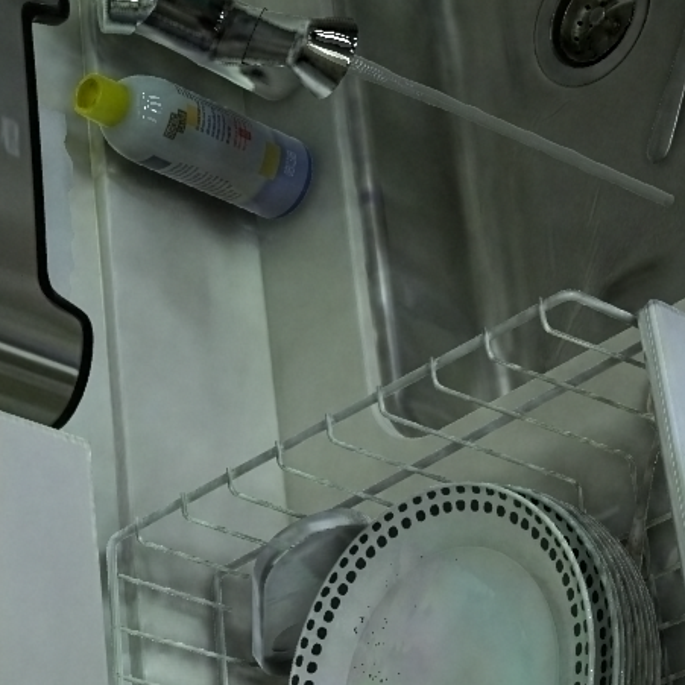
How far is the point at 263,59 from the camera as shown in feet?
6.614

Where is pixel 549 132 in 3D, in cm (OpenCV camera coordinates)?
(15.8, -16.0, 221.2)

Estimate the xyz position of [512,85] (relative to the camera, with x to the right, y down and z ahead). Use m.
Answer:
(0.132, -0.200, 2.254)

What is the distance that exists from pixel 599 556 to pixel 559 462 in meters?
0.154

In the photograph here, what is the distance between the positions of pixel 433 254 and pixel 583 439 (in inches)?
14.54

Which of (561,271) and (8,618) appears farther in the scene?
(561,271)

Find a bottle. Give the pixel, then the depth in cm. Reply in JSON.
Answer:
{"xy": [158, 126], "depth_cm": 207.3}

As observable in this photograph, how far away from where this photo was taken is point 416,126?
7.259ft

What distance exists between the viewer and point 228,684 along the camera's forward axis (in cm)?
196.8

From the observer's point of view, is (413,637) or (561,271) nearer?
(413,637)

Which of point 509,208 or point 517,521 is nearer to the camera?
point 517,521

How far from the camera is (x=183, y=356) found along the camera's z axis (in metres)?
2.077

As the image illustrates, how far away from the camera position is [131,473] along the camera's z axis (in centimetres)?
198.5

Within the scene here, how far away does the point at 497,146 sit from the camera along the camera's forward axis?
2.238 meters

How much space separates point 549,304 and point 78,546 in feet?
1.196

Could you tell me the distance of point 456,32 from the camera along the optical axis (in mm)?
2295

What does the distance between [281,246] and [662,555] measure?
1.573 ft

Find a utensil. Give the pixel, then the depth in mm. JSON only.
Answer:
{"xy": [653, 154], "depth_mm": 2119}

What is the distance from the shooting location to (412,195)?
217.3cm
